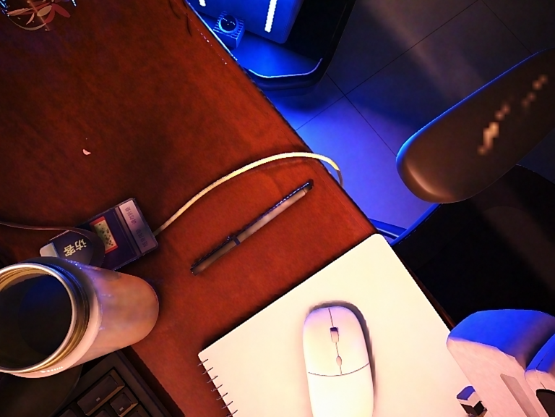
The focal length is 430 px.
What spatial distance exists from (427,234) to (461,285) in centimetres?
10.5

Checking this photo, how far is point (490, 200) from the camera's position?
76.8 cm

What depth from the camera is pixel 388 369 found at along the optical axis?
0.404 m

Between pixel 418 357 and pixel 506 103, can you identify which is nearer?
pixel 418 357

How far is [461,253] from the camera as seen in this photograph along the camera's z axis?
744 mm

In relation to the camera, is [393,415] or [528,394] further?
[393,415]

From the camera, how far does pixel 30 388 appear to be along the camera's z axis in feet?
1.095

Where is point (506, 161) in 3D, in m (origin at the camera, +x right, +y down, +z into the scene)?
(0.290, -0.059, 0.538)

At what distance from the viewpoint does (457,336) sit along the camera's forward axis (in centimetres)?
30.5

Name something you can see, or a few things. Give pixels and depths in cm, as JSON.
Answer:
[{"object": "tumbler bottle", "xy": [84, 325], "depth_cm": 22.6}, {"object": "pen", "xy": [201, 264], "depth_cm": 41.0}, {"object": "white cable", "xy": [212, 185], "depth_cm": 42.8}, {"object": "lanyard", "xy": [92, 236], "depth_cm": 40.2}, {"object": "id badge", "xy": [124, 229], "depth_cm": 41.6}, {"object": "white computer mouse", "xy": [346, 368], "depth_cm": 38.0}]

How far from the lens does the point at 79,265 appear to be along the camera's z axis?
24.7 cm

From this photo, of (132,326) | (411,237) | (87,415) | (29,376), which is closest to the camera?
(29,376)

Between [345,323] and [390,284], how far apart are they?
0.210ft

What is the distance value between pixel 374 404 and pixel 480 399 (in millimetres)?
100

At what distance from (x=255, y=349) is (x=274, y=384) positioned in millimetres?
36

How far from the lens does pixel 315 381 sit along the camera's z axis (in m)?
0.375

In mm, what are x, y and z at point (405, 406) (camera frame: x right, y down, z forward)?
(120, 185, 397)

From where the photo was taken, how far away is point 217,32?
1.124 meters
